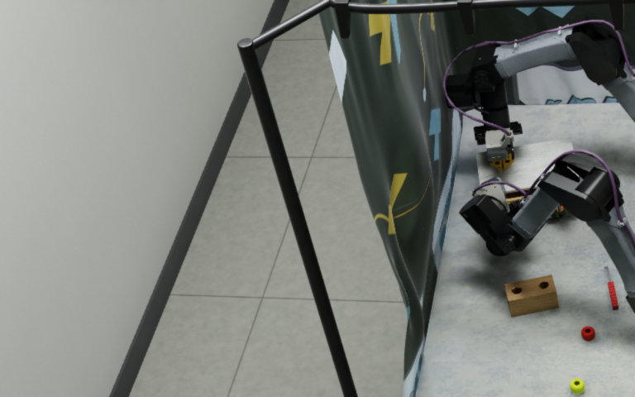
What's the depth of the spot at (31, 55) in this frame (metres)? about 3.82 m
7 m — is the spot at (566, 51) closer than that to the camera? yes
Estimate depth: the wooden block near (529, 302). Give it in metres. about 3.24 m
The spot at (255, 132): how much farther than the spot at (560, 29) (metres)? about 1.86 m
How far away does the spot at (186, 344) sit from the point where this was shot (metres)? about 4.45 m
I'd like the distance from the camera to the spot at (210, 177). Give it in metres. about 4.90 m
